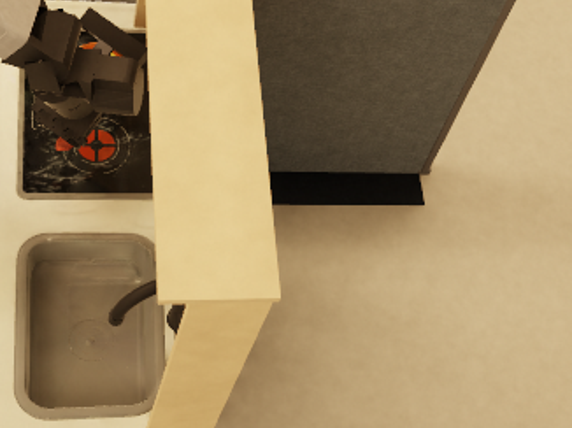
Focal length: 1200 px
From the camera, how far is the spot at pixel (414, 14), in m? Answer: 2.07
Find the real distance, not the image one, between the spot at pixel (414, 14) and the spot at pixel (471, 206). (in m) Answer: 0.59
For this photo, is the spot at pixel (174, 220) or the spot at pixel (283, 81) closer to the camera? Answer: spot at pixel (174, 220)
Is the spot at pixel (471, 206) less than 1 metre out from the lens? Answer: no
What's the straight distance from the spot at pixel (174, 220) over to the spot at pixel (172, 79), in m? Answer: 0.16
